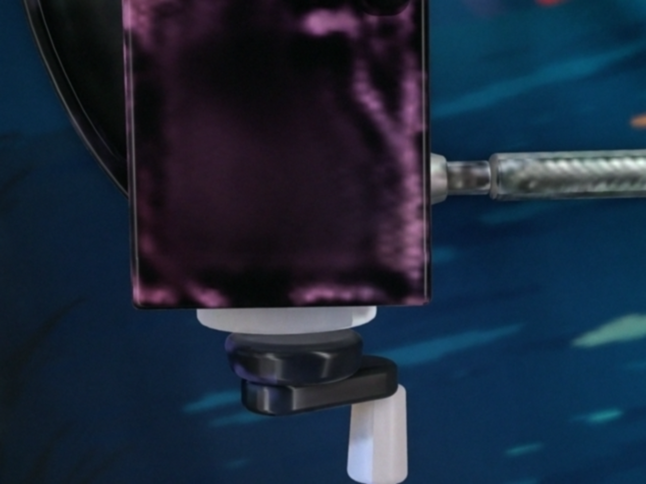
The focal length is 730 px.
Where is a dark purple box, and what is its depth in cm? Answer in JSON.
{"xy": [243, 162], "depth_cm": 10.5}
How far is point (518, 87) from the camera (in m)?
0.185
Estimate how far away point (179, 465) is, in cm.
19.5
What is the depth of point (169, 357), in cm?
19.3
